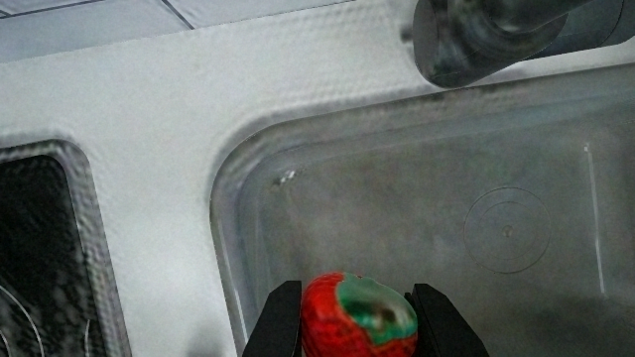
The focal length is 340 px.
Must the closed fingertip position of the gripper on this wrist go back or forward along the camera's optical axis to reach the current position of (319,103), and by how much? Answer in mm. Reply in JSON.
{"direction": "forward", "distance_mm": 24}

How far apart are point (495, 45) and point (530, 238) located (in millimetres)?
170

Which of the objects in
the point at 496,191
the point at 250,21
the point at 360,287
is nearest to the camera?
the point at 360,287

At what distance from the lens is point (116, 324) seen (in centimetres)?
15.8

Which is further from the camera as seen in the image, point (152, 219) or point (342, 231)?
point (342, 231)

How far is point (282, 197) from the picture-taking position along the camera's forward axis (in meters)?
0.222

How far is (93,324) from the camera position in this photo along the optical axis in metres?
0.157

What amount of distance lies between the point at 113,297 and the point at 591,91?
0.233 metres

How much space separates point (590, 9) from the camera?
111mm

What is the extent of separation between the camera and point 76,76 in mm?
153

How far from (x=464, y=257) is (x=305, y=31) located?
0.569 feet

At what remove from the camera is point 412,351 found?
0.349 ft

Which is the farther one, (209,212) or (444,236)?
(444,236)

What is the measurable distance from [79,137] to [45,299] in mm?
76

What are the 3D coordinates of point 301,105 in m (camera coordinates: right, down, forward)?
(-0.007, -0.033, 0.154)

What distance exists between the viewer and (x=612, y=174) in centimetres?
21.1

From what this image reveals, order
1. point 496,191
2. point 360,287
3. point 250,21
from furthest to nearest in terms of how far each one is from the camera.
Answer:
point 496,191 > point 250,21 > point 360,287

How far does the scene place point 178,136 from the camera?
0.155m

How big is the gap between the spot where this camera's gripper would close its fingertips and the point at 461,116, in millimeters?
93

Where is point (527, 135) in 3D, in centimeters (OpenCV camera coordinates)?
(13.2, -2.7, 21.5)

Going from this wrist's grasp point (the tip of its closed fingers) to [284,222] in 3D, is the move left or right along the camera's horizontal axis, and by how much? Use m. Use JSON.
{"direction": "left", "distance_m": 0.035}

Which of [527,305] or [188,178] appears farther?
[527,305]

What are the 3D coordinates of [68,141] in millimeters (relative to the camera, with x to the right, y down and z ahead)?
(-113, -17, 155)

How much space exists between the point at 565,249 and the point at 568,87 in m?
0.129

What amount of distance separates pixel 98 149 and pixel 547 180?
0.848 feet

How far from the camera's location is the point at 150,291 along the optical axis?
0.160m

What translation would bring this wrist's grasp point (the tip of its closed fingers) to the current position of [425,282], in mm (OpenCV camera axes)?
(58, 21, 98)
